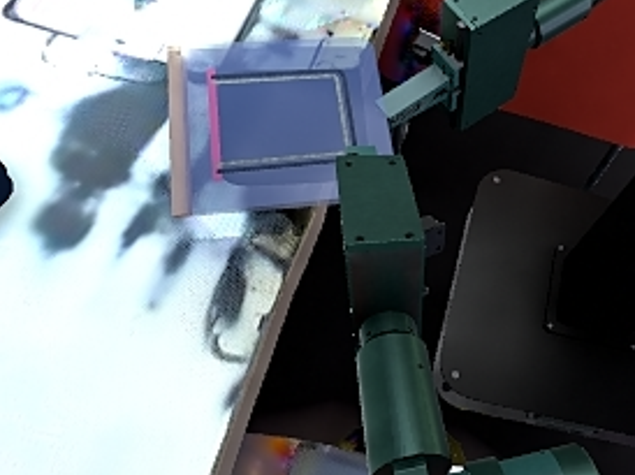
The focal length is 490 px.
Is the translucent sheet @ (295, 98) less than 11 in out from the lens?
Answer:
no
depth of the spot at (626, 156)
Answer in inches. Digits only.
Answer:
54.2
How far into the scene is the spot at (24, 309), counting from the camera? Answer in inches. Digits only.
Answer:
18.3
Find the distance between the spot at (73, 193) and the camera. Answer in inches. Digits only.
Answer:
20.1
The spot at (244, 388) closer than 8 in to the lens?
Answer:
no
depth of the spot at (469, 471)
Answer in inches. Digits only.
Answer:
8.3
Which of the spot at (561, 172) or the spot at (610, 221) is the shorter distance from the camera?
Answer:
spot at (610, 221)
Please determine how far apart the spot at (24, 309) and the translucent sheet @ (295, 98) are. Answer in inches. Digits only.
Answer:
11.0
